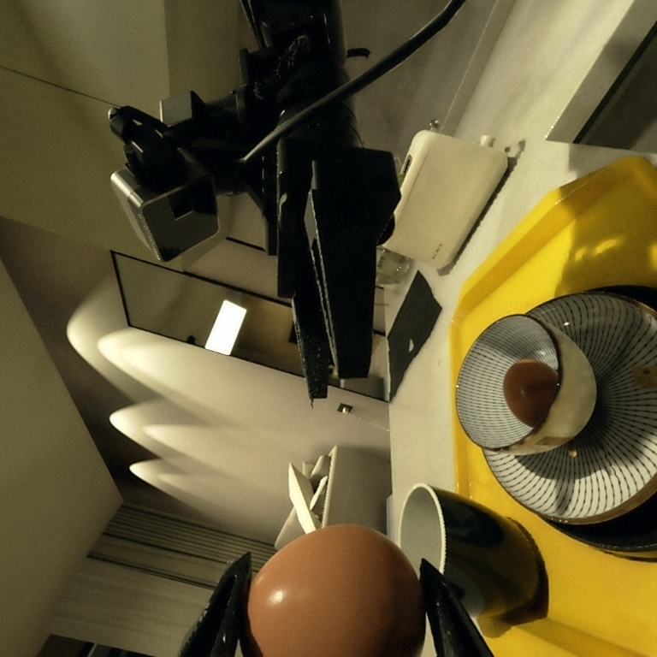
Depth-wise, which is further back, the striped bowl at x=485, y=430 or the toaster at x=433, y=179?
Of the pair the striped bowl at x=485, y=430 and the toaster at x=433, y=179, the one farther out is the toaster.
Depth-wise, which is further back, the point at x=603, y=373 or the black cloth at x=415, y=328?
Of the pair the point at x=603, y=373 and the black cloth at x=415, y=328, the one farther out is the black cloth at x=415, y=328.
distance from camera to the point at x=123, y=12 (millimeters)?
The distance from the camera to the point at x=123, y=12 is 567 mm.
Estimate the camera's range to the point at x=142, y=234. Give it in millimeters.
The distance from the camera to the point at x=142, y=234 is 146 mm.
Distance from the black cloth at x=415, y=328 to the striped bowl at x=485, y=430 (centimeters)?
A string stretched from the striped bowl at x=485, y=430 to the black cloth at x=415, y=328 would measure 45.7 cm.
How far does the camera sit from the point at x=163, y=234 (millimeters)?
From where the picture was taken, the point at x=163, y=234 is about 143 mm away.
